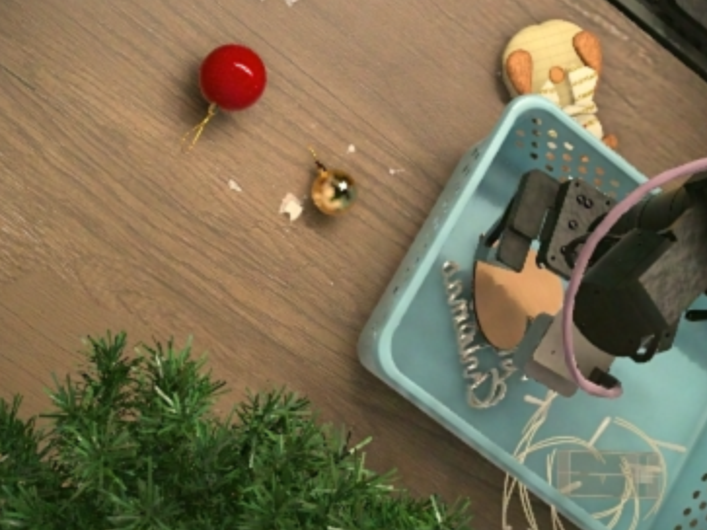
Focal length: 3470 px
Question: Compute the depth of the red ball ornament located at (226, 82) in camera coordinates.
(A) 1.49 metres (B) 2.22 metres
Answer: B

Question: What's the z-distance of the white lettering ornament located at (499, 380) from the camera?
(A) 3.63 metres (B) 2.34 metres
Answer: B

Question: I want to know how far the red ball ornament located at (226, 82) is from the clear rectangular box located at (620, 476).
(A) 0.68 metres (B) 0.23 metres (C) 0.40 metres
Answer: C

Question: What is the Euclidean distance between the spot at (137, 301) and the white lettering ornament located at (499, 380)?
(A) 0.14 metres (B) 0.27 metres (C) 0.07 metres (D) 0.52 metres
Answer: B

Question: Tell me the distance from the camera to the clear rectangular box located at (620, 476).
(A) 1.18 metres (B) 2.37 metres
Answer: B

